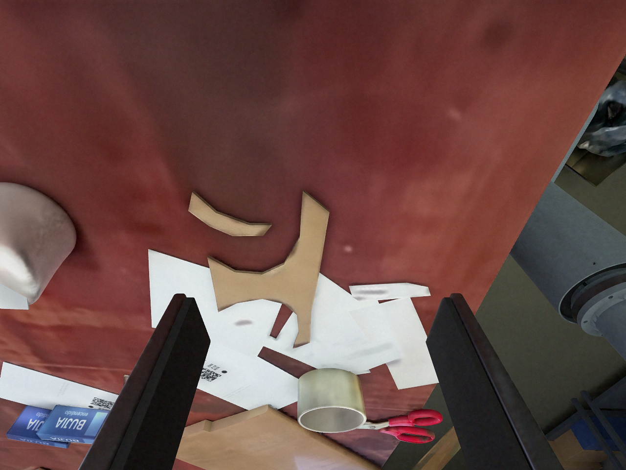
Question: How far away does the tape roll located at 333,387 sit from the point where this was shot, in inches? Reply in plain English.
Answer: Approximately 14.6 inches.

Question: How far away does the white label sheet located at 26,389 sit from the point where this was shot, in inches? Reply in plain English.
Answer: Approximately 17.6 inches.

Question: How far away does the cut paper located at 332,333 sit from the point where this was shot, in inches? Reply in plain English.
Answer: Approximately 13.6 inches.

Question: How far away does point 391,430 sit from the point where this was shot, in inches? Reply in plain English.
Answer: Approximately 19.5 inches.

